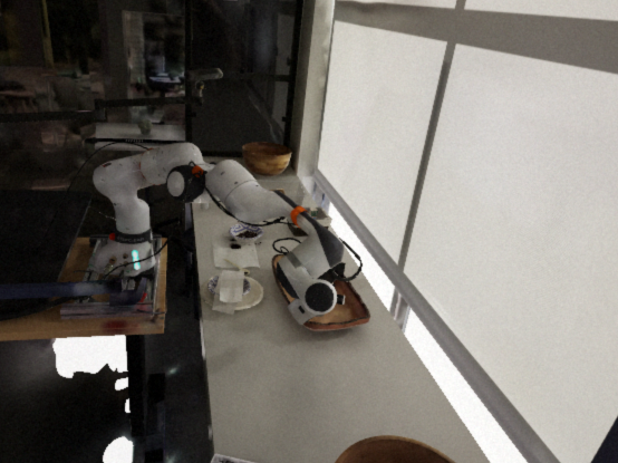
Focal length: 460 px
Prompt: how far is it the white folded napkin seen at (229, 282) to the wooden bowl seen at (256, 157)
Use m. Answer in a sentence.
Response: The 3D distance between the white folded napkin seen at (229, 282) and the wooden bowl seen at (256, 157) comes to 1.21 m.

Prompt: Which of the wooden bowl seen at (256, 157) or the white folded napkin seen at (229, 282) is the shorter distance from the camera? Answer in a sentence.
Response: Of the wooden bowl seen at (256, 157) and the white folded napkin seen at (229, 282), the lower depth value goes to the white folded napkin.

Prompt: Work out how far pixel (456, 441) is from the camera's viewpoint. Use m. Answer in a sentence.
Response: In camera coordinates, pixel (456, 441) has a depth of 1.17 m.

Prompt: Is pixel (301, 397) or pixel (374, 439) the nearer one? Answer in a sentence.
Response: When pixel (301, 397) and pixel (374, 439) are compared by distance to the camera, the closer is pixel (374, 439).

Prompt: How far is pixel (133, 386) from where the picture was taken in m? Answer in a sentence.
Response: The depth at pixel (133, 386) is 1.82 m.

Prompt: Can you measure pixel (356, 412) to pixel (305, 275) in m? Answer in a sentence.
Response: The segment joining pixel (356, 412) and pixel (305, 275) has a length of 0.40 m.

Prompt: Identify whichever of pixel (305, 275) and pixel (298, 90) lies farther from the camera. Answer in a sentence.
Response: As for pixel (305, 275) and pixel (298, 90), the farther away is pixel (298, 90).

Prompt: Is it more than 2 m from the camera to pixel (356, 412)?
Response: No

